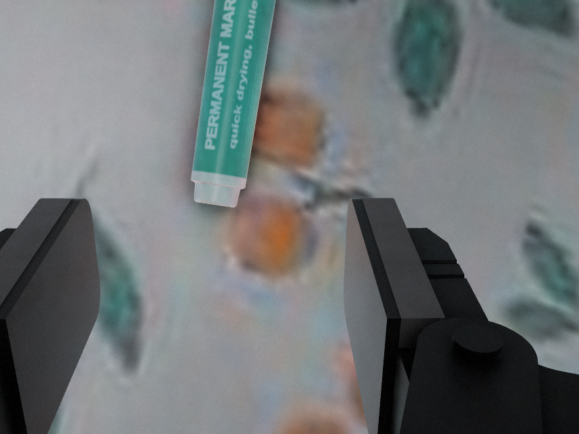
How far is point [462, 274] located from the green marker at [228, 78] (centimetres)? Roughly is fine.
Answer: 10 centimeters.
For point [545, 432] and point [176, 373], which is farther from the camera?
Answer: Point [176, 373].
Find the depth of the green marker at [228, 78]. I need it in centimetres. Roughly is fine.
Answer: 18 centimeters.
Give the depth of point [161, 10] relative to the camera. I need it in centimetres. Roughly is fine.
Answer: 19 centimeters.
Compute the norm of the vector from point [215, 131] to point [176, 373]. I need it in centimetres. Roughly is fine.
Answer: 7 centimeters.
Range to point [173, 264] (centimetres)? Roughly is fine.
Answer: 20 centimeters.
